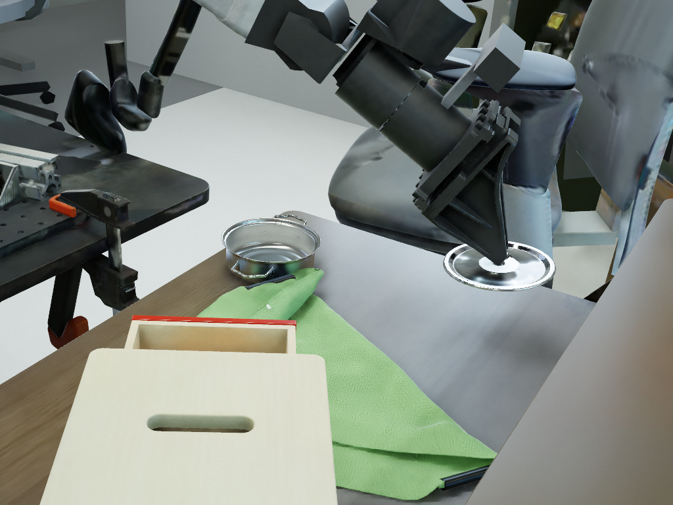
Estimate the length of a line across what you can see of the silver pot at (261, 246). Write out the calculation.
Actual span ≈ 9.8 cm
Opposite edges: (226, 257), (318, 234)
Span in pixels = sqrt((318 - 226)^2 + (257 - 234)^2) = 95 px
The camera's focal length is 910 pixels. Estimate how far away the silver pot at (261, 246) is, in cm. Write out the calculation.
Depth = focal length * actual span / span in pixels = 910 * 9.8 / 95 = 93.9 cm
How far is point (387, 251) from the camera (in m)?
0.965
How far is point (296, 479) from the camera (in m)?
0.474
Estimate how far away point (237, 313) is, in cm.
82.3
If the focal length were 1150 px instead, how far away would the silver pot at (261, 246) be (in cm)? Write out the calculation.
Depth = focal length * actual span / span in pixels = 1150 * 9.8 / 95 = 118.6 cm
